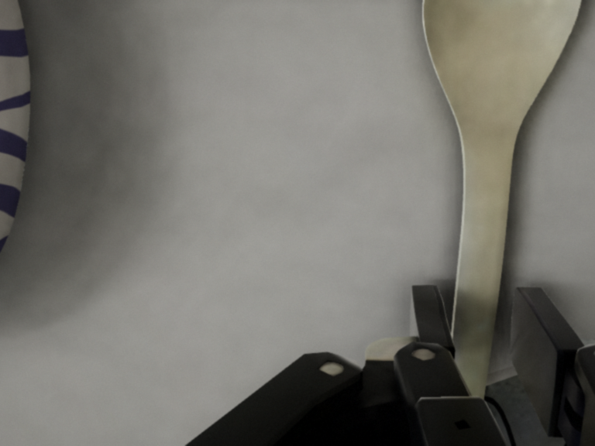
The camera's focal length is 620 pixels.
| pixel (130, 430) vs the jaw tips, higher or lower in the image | lower |
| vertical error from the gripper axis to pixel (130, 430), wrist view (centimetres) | down 4.1 |
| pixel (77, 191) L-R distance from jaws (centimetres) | left 10.6 |
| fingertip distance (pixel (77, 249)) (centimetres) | 11.1 |
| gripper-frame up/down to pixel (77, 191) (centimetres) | up 3.5 |
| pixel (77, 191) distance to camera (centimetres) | 16.6 |
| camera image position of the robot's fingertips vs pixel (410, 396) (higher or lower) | higher |
